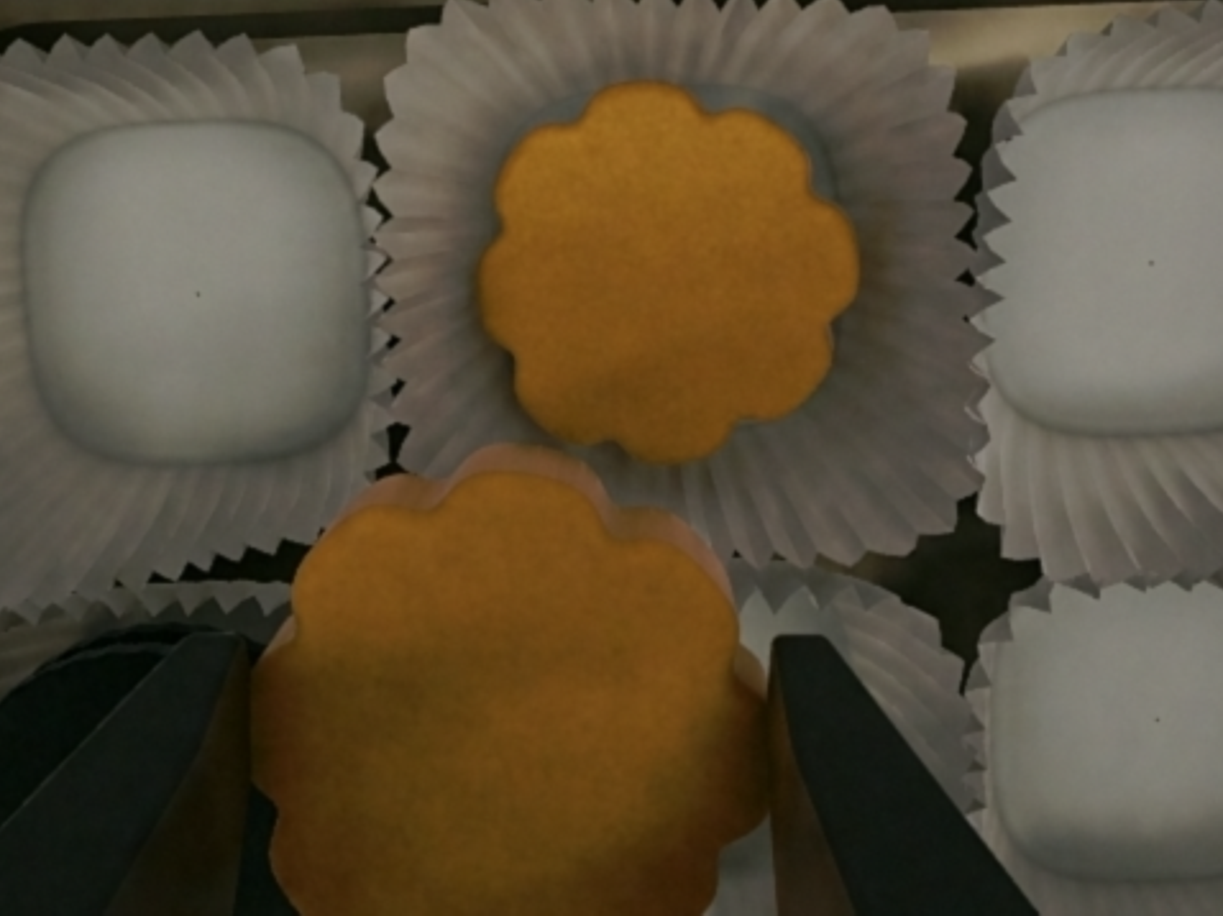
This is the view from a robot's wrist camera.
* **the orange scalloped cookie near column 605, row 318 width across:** 1.5 inches
